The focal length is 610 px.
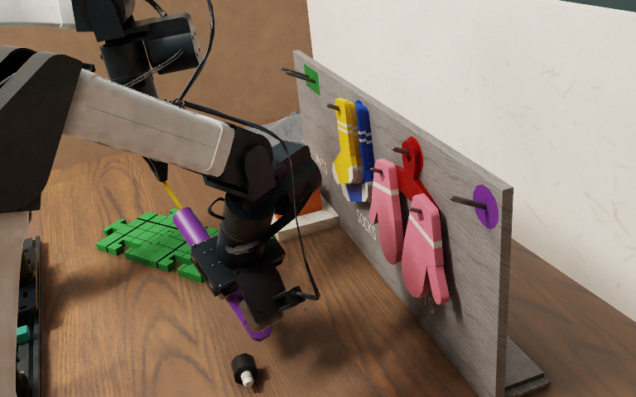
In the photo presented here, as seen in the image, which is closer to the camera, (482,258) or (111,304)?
(482,258)

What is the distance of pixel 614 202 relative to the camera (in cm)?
77.6

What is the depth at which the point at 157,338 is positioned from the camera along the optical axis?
2.867 ft

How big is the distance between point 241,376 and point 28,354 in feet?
1.040

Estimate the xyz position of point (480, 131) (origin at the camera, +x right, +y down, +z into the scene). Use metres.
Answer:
(0.270, -0.111, 1.010)

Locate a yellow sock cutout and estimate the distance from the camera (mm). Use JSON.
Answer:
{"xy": [347, 160], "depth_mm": 861}

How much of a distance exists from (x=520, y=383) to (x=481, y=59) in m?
0.499

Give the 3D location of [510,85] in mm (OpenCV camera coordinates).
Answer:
(287, -169, 907)

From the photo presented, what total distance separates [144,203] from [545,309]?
0.822 m

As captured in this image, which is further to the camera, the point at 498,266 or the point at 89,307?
the point at 89,307

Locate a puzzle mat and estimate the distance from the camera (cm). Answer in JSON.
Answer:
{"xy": [152, 228], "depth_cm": 114.3}

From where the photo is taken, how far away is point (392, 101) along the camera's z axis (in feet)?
4.190

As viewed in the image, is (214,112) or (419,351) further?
(419,351)

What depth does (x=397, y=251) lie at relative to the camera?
788 millimetres

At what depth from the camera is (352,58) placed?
141.0cm

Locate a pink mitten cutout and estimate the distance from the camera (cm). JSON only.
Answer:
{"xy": [420, 240], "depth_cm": 71.2}

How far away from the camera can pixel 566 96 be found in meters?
0.805

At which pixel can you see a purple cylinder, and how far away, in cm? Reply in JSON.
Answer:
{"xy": [190, 220], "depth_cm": 85.3}

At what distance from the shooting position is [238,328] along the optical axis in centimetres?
87.4

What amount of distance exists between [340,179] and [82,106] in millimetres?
489

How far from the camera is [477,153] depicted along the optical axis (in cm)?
103.6
